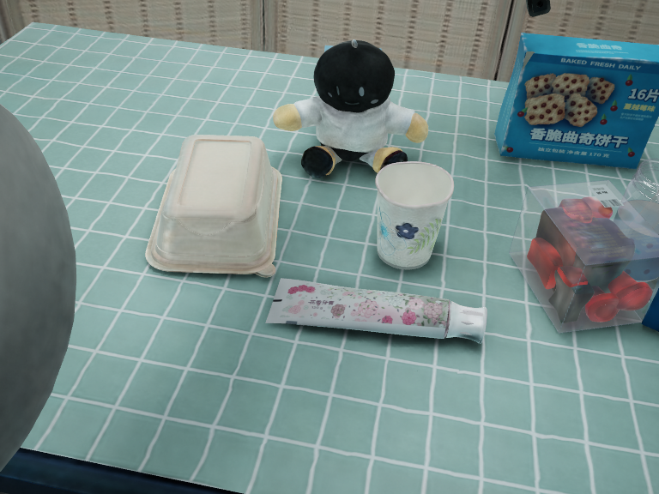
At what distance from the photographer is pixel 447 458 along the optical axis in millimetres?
485

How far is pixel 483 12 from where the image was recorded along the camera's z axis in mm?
1287

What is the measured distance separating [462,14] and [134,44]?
2.108ft

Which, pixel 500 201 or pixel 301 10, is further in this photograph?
pixel 301 10

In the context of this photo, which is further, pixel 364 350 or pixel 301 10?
pixel 301 10

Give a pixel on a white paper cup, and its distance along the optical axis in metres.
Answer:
(414,207), 0.581 metres

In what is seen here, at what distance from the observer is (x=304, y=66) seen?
3.175 feet

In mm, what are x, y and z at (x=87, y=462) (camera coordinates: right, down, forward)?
(-172, 153, 473)

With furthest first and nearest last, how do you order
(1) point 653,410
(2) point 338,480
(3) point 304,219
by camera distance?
(3) point 304,219 > (1) point 653,410 > (2) point 338,480

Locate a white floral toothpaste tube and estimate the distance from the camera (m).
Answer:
[428, 319], 0.554 m

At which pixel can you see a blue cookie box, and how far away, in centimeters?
(547,86), 74.2 centimeters

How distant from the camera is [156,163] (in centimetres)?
76.3

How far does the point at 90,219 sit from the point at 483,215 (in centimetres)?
41.0

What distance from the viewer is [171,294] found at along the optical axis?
0.601 m

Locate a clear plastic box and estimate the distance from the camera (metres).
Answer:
(568, 266), 0.559 metres

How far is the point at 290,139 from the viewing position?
81.6 cm

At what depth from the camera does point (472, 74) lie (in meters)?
1.369

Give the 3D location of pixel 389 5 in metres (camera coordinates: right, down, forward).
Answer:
(0.119, -0.476, 1.315)

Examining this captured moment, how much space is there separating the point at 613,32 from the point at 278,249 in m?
0.948

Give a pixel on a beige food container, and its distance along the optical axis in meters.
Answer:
(218, 186), 0.640 meters

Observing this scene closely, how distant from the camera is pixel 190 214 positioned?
60.5 centimetres

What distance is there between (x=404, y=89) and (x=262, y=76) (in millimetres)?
200
